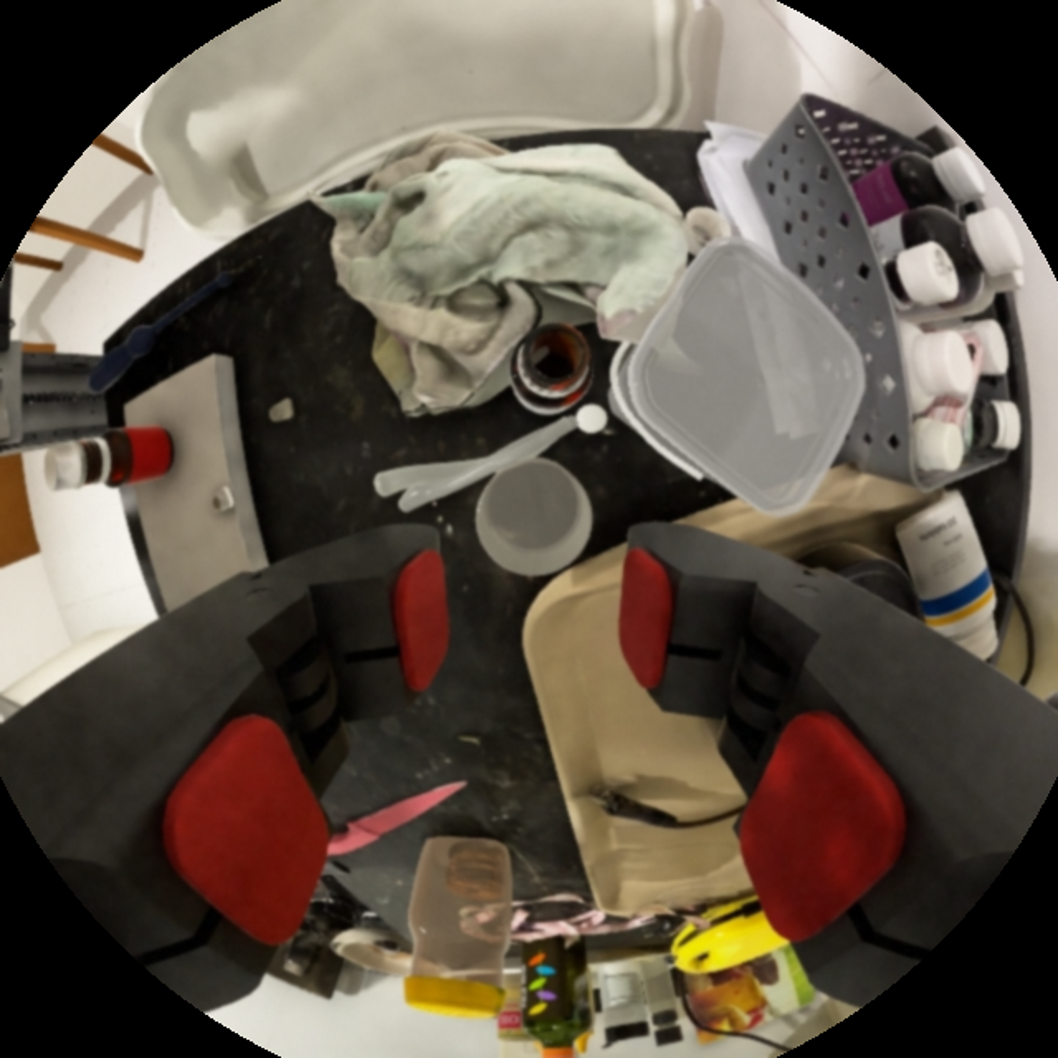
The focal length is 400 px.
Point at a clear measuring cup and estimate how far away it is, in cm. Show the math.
Pixel: (539, 516)
Edge pixels: (533, 458), (533, 574)
Span in the image = 574 - 458 = 116 px
Real span ≈ 4.8 cm
Depth = focal length × real span / span in the image = 400 × 4.8 / 116 = 16.6 cm
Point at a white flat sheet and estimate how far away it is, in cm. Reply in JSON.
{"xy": [710, 144], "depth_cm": 13.9}
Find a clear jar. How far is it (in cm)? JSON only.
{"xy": [476, 916], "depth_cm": 18.2}
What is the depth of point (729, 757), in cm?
7.1
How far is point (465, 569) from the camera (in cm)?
20.3
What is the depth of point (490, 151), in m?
0.13
